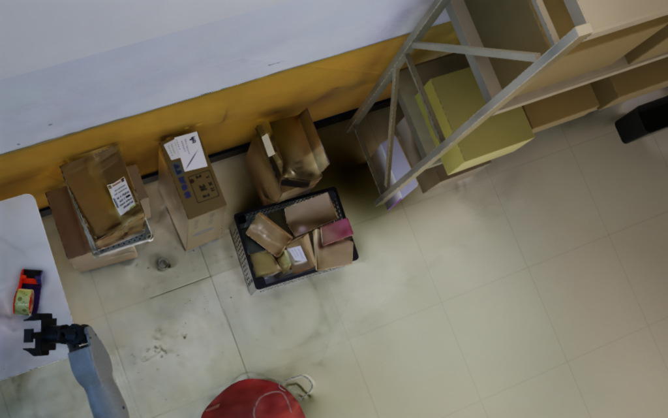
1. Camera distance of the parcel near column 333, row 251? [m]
3.38 meters
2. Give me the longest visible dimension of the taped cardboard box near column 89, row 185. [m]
0.34 meters
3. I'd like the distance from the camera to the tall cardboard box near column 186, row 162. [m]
3.01 meters
